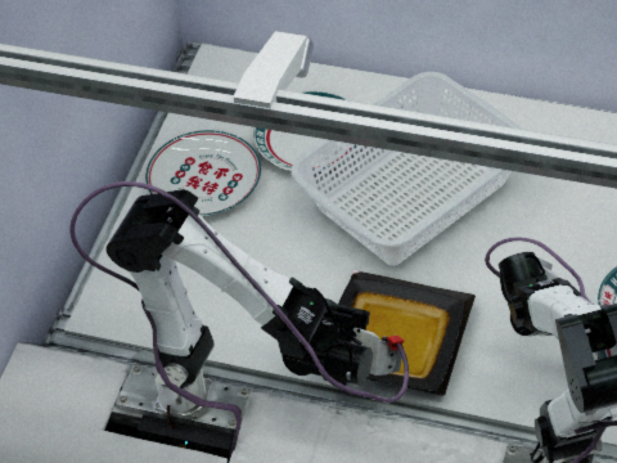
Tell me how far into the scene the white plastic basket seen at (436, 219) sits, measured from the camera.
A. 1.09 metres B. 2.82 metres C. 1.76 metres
B
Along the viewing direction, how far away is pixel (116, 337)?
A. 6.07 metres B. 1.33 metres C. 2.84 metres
C
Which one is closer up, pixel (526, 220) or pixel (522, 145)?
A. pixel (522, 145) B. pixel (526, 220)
A
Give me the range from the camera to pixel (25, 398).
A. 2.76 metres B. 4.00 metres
A
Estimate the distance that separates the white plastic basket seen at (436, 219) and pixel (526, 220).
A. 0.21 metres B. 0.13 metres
A
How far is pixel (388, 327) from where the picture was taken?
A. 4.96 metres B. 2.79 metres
B
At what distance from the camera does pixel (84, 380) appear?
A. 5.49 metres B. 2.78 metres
B
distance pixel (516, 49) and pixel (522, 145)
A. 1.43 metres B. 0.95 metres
A
